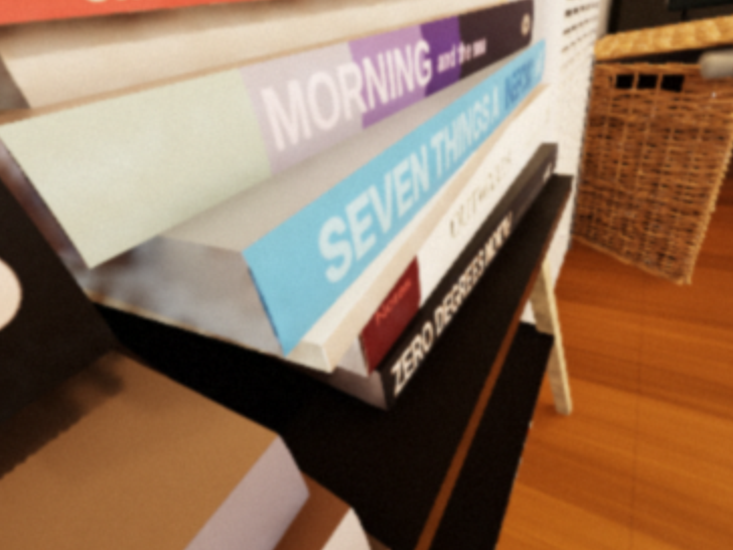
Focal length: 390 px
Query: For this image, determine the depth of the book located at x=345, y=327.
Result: roughly 2.7 inches
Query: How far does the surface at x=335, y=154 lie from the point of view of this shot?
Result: roughly 3.3 inches
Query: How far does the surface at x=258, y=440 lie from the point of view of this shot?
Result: roughly 2.4 inches
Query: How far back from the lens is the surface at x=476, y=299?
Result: roughly 6.0 inches
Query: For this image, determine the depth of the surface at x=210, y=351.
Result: roughly 6.0 inches
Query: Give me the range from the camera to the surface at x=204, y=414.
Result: roughly 2.6 inches
